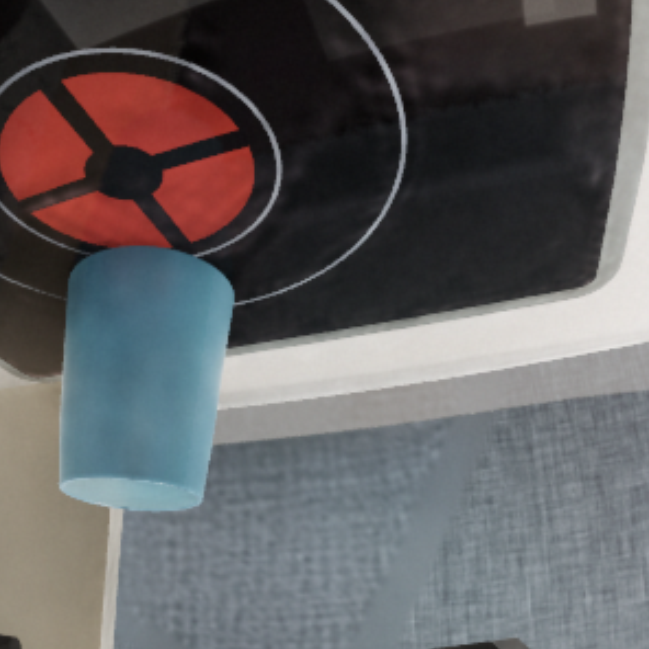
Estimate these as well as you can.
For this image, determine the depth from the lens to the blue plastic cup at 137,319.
12.5 cm

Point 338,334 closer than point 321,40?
no

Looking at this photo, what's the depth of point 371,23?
8.6 cm

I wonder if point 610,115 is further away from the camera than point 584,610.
no

